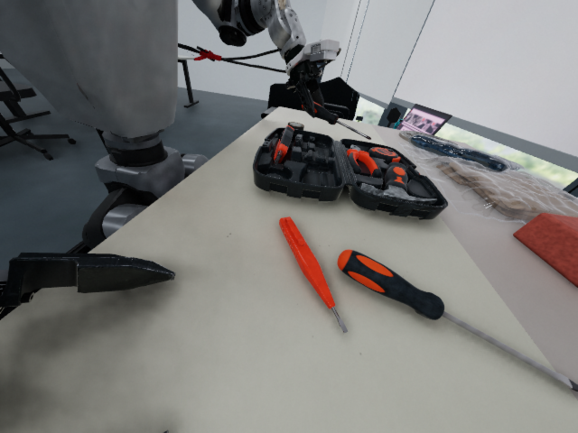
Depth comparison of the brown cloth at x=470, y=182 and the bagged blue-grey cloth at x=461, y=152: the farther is the bagged blue-grey cloth.
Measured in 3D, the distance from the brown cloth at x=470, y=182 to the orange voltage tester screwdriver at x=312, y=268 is 39 cm.
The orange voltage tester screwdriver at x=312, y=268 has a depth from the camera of 16 cm.
